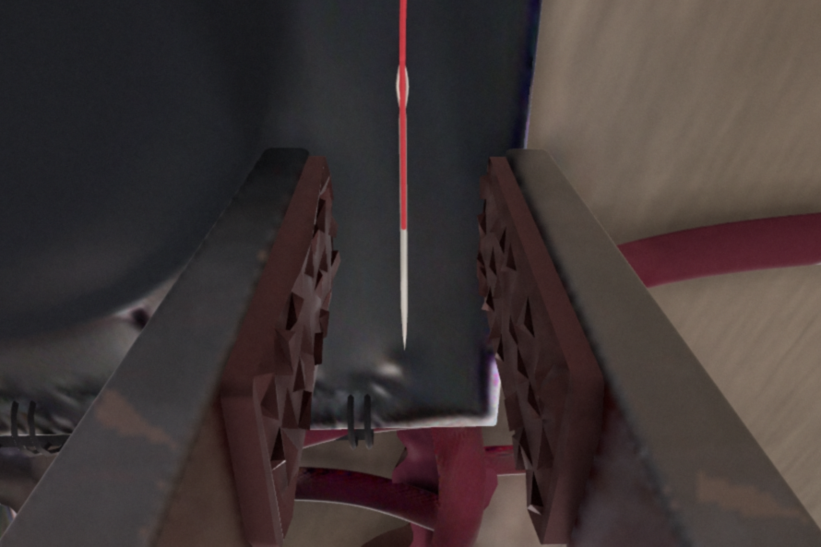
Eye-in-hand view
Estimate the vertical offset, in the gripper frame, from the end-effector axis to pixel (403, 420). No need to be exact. 4cm down.
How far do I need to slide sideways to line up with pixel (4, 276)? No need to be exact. 6cm left.
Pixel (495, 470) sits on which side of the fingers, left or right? Right.
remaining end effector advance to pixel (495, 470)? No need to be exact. About 1cm.
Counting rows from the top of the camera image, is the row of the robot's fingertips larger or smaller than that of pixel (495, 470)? Smaller.
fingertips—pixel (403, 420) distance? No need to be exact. About 4cm.
